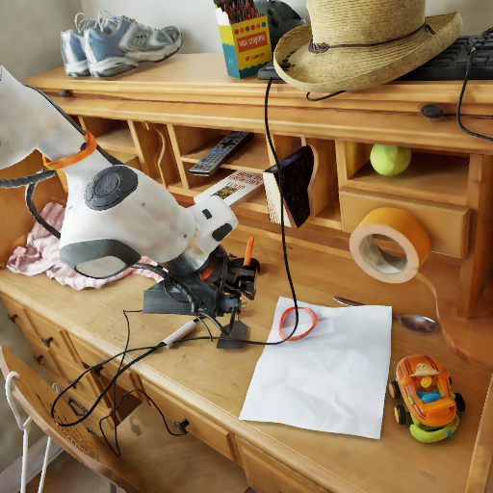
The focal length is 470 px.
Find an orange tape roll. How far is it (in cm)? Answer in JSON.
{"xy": [419, 240], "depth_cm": 71.3}
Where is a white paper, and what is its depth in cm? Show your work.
Pixel: (337, 376)
Edges: (261, 355), (387, 373)
Apparent span = √((387 - 261)² + (373 - 355)²) = 127 px
Real span ≈ 21.6 cm
Depth = focal length × real span / apparent span = 470 × 21.6 / 127 = 79.9 cm
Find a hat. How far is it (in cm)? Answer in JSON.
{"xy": [337, 38], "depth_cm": 64.8}
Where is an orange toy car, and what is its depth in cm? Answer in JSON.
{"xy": [416, 388], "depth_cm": 68.6}
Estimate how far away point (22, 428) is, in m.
0.82
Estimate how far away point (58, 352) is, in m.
1.24
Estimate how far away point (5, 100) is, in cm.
43.9
